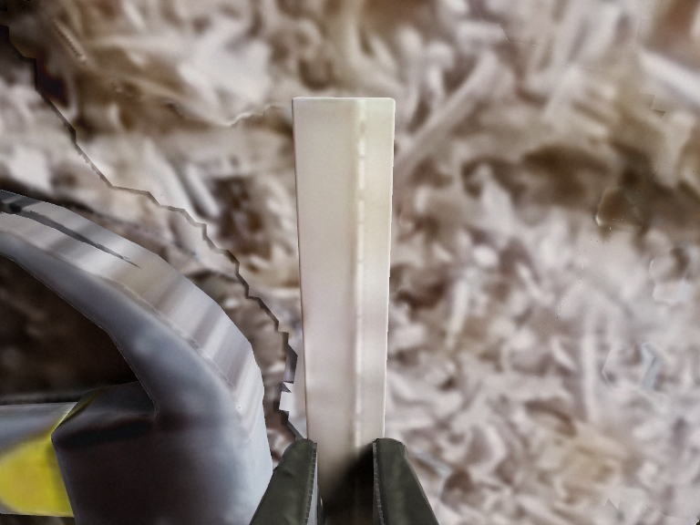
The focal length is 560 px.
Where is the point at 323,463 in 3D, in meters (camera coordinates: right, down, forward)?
(-0.005, 0.034, 0.096)

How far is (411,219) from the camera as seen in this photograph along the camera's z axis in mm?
139

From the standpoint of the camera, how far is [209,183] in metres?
0.138

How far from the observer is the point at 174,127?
5.22 inches

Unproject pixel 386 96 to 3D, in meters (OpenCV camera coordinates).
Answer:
(0.008, -0.038, 0.130)

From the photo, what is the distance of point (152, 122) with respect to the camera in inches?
5.21

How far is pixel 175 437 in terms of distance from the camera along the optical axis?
0.434ft

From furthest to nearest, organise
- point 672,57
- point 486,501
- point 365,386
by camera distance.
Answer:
point 486,501 → point 672,57 → point 365,386

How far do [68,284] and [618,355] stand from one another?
5.46 inches

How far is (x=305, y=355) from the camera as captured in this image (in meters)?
0.090

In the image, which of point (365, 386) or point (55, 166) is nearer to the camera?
point (365, 386)

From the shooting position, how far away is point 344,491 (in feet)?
0.321

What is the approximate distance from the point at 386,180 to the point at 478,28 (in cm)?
6.3

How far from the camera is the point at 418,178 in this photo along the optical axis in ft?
0.447

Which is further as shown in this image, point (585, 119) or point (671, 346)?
point (671, 346)

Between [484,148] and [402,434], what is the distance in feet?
0.270

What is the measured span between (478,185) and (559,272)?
3.1 cm
